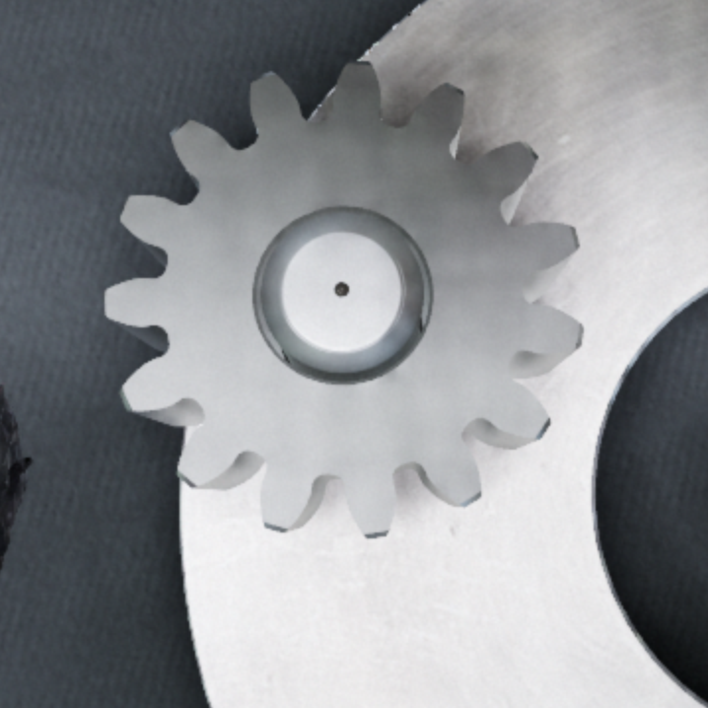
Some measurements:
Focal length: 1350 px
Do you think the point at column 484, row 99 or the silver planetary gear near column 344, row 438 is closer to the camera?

silver planetary gear near column 344, row 438

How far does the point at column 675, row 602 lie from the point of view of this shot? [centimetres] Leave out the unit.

14.7

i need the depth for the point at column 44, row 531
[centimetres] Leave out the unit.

14.9

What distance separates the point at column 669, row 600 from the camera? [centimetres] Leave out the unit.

14.7

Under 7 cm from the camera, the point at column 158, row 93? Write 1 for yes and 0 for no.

0

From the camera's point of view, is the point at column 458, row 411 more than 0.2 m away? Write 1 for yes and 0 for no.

0

